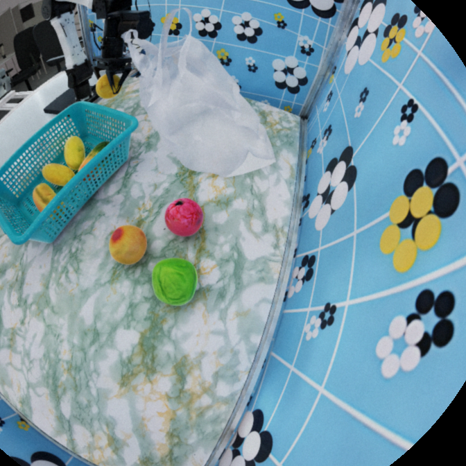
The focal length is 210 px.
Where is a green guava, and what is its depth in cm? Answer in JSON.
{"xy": [179, 279], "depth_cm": 28.8}
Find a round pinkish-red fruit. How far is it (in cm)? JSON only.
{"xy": [186, 221], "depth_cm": 34.3}
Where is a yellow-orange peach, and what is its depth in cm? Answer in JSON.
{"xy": [130, 241], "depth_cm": 31.8}
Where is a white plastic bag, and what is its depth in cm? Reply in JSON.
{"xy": [210, 131], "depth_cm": 40.0}
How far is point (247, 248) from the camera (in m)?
0.394
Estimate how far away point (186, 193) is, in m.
0.440
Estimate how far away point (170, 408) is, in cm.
25.2
